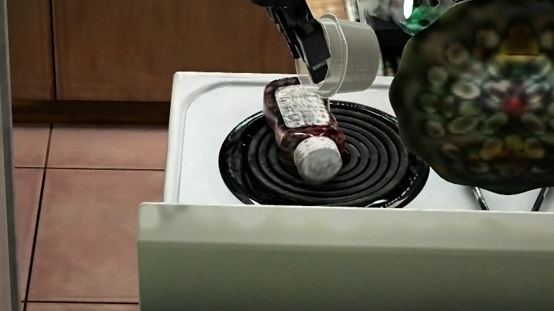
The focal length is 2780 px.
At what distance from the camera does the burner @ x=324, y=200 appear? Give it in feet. About 10.4 feet
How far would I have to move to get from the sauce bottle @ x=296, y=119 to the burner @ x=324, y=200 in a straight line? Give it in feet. About 0.3 feet
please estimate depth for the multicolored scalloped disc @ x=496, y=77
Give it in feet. About 8.3 feet
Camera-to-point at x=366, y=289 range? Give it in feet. About 9.2 feet
